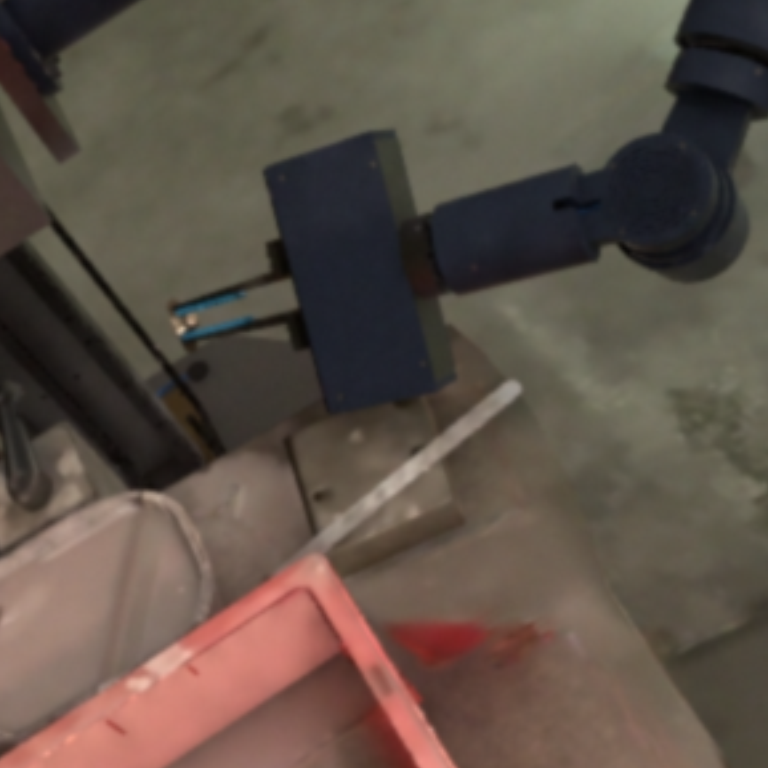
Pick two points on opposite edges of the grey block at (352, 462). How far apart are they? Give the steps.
Physical size ≈ 9.9 cm
Endpoints: (297, 487), (435, 426)
Size in the image = √((435 - 297)² + (487 - 426)²) = 151 px
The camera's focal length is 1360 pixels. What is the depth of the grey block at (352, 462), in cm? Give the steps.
Distance from the camera = focal length × physical size / size in the image = 1360 × 9.9 / 151 = 89.2 cm
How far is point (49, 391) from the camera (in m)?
1.335
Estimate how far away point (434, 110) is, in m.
2.213
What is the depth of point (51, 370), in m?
1.358
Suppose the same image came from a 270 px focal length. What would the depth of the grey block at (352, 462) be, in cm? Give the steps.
Distance from the camera = focal length × physical size / size in the image = 270 × 9.9 / 151 = 17.7 cm
